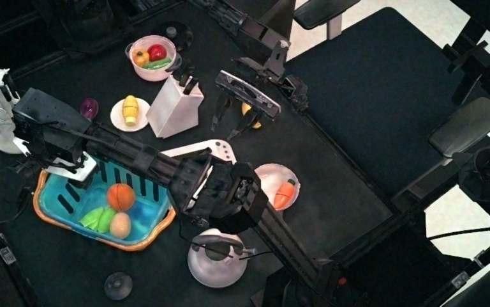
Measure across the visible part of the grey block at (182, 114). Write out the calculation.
Physical size ≈ 11.9 cm
Opposite edges: (155, 98), (198, 124)
Size in pixels = sqrt((198 - 155)^2 + (124 - 98)^2) = 50 px
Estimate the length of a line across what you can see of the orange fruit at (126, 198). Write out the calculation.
Physical size ≈ 5.5 cm
Opposite edges: (126, 184), (126, 209)
Size in pixels = 209 - 184 = 25 px
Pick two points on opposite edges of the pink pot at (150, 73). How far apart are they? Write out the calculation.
Physical size ≈ 12.3 cm
Opposite edges: (142, 37), (166, 77)
Size in pixels = sqrt((166 - 142)^2 + (77 - 37)^2) = 47 px
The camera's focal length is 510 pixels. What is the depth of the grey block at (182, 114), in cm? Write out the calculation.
Distance from the camera = focal length * physical size / size in pixels = 510 * 11.9 / 50 = 121.4 cm
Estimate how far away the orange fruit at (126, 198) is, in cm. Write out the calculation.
Distance from the camera = focal length * physical size / size in pixels = 510 * 5.5 / 25 = 112.2 cm
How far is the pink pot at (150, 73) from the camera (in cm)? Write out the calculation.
Distance from the camera = focal length * physical size / size in pixels = 510 * 12.3 / 47 = 133.5 cm
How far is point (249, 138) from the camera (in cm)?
123.8
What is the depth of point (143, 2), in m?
1.46
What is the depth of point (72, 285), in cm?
103.9
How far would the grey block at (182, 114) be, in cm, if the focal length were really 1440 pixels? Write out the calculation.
Distance from the camera = focal length * physical size / size in pixels = 1440 * 11.9 / 50 = 342.7 cm
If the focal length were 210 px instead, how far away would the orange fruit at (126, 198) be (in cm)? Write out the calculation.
Distance from the camera = focal length * physical size / size in pixels = 210 * 5.5 / 25 = 46.2 cm
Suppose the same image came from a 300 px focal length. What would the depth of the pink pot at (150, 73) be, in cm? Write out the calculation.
Distance from the camera = focal length * physical size / size in pixels = 300 * 12.3 / 47 = 78.5 cm
